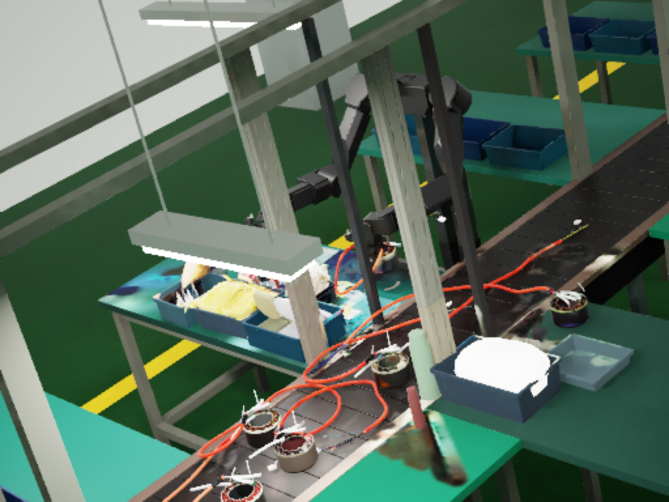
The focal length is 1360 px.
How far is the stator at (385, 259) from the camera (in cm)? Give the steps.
True size: about 10.6 cm
Edge pixels: (384, 272), (388, 243)
Size in pixels = sqrt((388 - 384)^2 + (272 - 243)^2) = 29 px
Depth = focal length * true size / size in pixels = 1360 * 10.6 / 29 = 497.1 cm
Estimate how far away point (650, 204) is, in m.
4.880
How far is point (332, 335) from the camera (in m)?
4.495
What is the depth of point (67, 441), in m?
4.331
